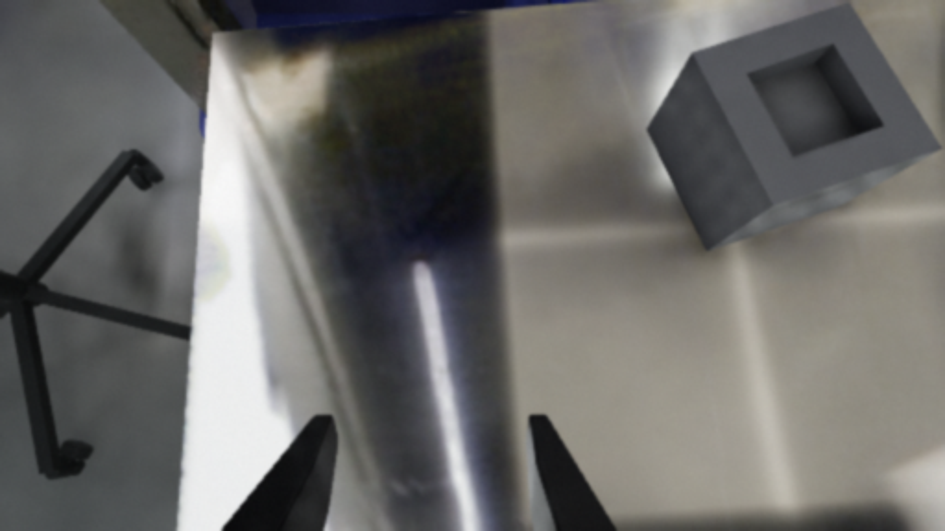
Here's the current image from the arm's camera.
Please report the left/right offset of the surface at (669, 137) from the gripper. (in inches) 5.1 inches to the right.
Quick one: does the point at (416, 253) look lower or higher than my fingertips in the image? Higher.
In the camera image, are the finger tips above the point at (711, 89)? No.
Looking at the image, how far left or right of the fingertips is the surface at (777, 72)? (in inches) 6.8 inches to the right.
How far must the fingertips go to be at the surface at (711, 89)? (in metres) 0.233 metres.
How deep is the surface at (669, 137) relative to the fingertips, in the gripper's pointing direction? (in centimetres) 23.2 centimetres.
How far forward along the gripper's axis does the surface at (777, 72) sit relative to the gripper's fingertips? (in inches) 8.4 inches.
